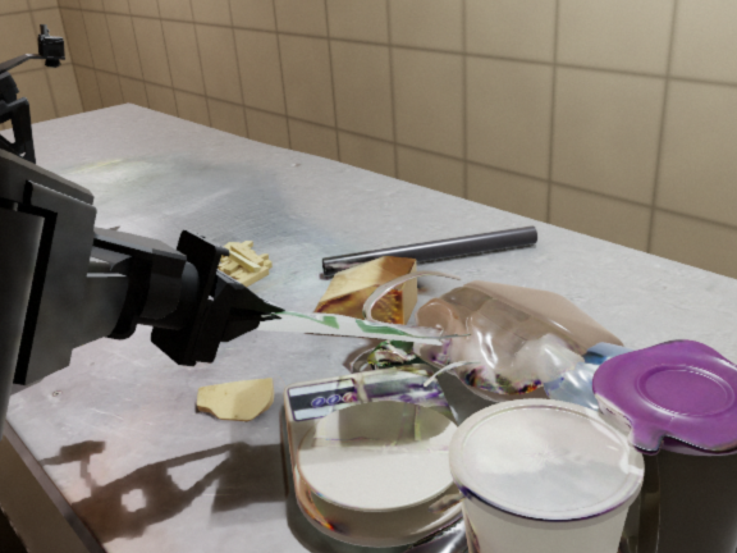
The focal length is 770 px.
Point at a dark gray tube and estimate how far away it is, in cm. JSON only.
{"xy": [439, 248], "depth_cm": 103.9}
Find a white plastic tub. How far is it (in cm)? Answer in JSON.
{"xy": [530, 466], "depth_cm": 48.1}
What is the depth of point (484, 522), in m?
0.47
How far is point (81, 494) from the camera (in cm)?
66.8
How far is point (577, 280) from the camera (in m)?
0.97
